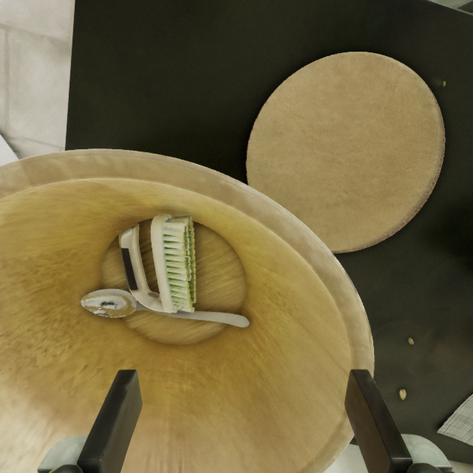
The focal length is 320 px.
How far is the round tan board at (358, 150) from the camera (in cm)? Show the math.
Physical size ≈ 17.9 cm
Edge pixels: (278, 86), (424, 203)
Size in pixels = √((424 − 278)² + (203 − 86)²) = 187 px
Depth = focal length × physical size / size in pixels = 320 × 17.9 / 187 = 30.6 cm
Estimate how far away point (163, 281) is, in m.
0.295
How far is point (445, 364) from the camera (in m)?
0.399
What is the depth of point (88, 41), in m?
0.270
